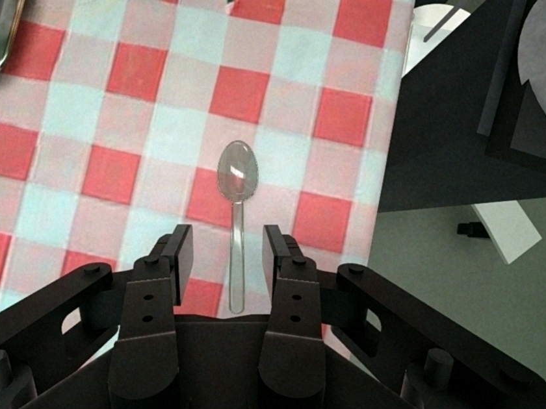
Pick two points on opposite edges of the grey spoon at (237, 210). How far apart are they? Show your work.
Real span ~ 12.7 cm
Edge pixels: (237, 140), (237, 314)
Span in the image = 314 - 140 = 174 px
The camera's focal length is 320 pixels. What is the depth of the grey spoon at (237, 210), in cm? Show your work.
Depth = focal length * real span / span in the image = 320 * 12.7 / 174 = 23.4 cm
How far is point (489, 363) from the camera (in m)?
0.069
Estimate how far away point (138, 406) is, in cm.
5.1
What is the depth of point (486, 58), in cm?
26.1
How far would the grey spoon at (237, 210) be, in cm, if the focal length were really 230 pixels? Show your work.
Depth = focal length * real span / span in the image = 230 * 12.7 / 174 = 16.8 cm
